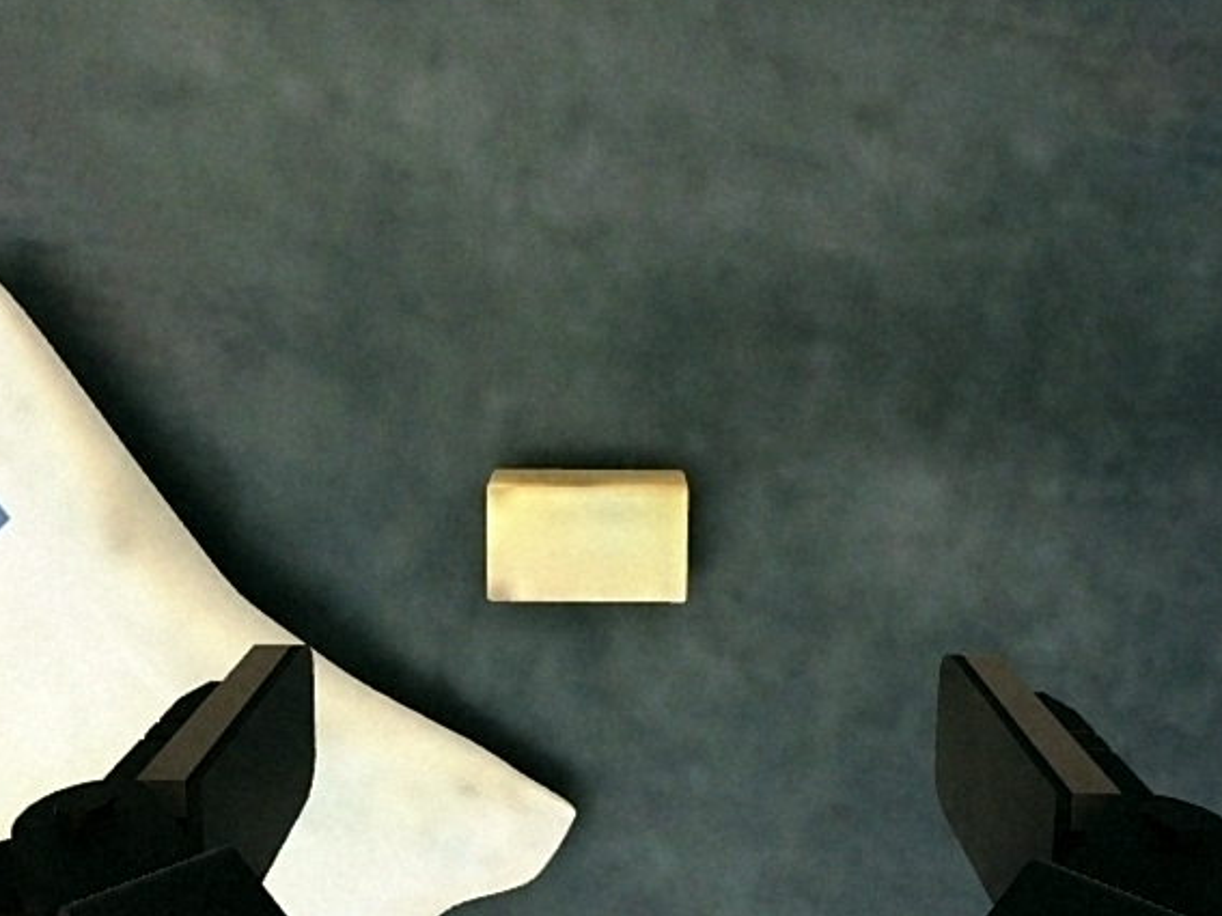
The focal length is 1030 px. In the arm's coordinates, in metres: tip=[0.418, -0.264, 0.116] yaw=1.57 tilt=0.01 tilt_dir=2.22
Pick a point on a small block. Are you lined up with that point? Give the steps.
Small block: pixel (615, 548)
Going straight down, the gripper lands at: (622, 556)
Offset right in the picture ≈ -0.001 m
Offset up in the picture ≈ 0.002 m
Picture right, in the arm's axes = (cos(yaw), sin(yaw)) = (cos(1.57), sin(1.57)) = (0.001, 1.000)
Picture up, in the arm's axes = (-sin(yaw), cos(yaw)) = (-1.000, 0.001)
Move = offset right * picture right + offset up * picture up = -0.001 * (0.001, 1.000) + 0.002 * (-1.000, 0.001) = (-0.002, -0.001) m
New position = tip + move = (0.418, -0.264) + (-0.002, -0.001) = (0.416, -0.265) m
Length of the move = sqrt((-0.002)^2 + (-0.001)^2) = 0.002 m
Lined up (within 0.02 m)? 0.002 < 0.02, so yes
